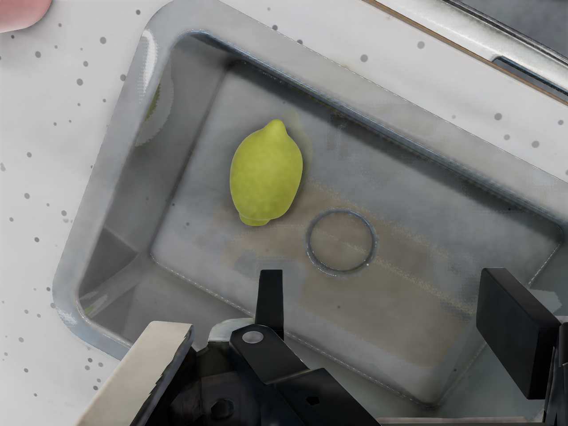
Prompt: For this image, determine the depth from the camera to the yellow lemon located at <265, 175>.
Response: The yellow lemon located at <265, 175> lies at roughly 25.8 centimeters from the camera.

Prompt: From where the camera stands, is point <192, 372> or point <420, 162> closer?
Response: Measured from the camera, the closer of point <192, 372> and point <420, 162> is point <192, 372>.

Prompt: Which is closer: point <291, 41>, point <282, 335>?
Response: Between point <282, 335> and point <291, 41>, the nearer to the camera turns out to be point <282, 335>.

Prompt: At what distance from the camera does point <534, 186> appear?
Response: The depth of point <534, 186> is 21.0 centimeters.

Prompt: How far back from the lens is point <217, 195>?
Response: From where the picture was taken, point <217, 195> is about 30.7 centimeters away.

